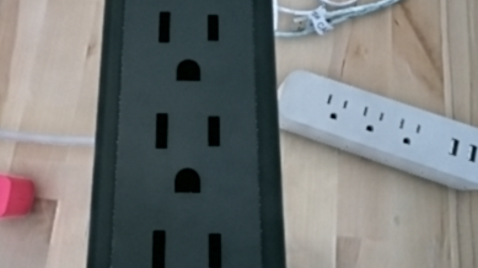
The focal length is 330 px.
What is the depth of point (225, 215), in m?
0.075
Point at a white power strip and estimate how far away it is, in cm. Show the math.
Location: (430, 154)
Edge pixels: (380, 162), (400, 102)
Apparent size = √((400 − 380)² + (162 − 102)²) = 63 px
Actual size ≈ 5.0 cm
Depth = focal length × actual size / apparent size = 330 × 5.0 / 63 = 26.2 cm
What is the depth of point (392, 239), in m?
0.266
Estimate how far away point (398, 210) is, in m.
0.270
